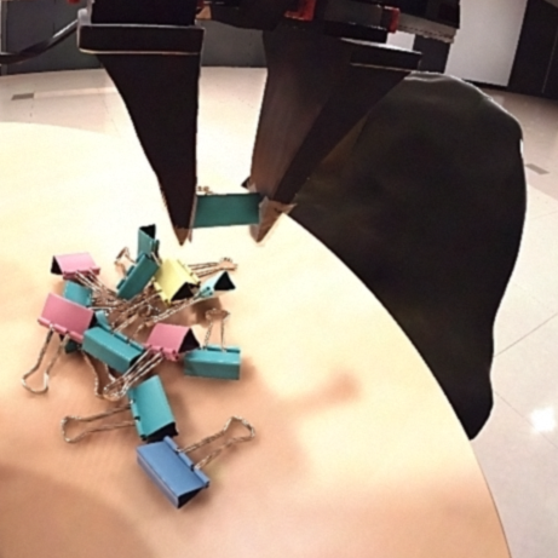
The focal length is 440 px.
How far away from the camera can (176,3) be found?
8.0 centimetres

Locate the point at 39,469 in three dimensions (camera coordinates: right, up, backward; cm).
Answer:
(-9.4, -7.8, -14.4)

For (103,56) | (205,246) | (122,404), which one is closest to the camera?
(103,56)

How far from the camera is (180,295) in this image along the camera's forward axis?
219 millimetres

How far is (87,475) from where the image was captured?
14.8 centimetres

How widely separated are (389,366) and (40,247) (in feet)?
0.74

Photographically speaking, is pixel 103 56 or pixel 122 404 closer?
pixel 103 56

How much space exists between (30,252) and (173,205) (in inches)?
7.04

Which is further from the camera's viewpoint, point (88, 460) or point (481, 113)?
point (481, 113)

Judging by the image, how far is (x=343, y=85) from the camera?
10.8cm

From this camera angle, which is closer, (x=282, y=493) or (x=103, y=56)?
(x=103, y=56)

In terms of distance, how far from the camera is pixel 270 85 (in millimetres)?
137

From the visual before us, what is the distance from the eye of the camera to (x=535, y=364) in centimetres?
130.0

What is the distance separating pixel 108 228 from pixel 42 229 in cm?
4.8

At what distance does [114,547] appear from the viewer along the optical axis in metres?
0.13

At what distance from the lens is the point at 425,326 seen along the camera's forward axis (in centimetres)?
58.3

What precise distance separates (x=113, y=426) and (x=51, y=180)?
254 mm

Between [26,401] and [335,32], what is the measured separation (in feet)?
0.62

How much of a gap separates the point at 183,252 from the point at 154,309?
6.2 cm

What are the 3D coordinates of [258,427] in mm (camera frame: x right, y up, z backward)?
(-9, -64, -180)

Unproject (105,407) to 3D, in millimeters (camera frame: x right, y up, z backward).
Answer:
(-75, -58, -175)

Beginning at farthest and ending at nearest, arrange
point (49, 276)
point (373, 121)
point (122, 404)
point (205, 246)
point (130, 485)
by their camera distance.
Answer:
point (373, 121) → point (205, 246) → point (49, 276) → point (122, 404) → point (130, 485)

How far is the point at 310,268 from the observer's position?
0.28 metres
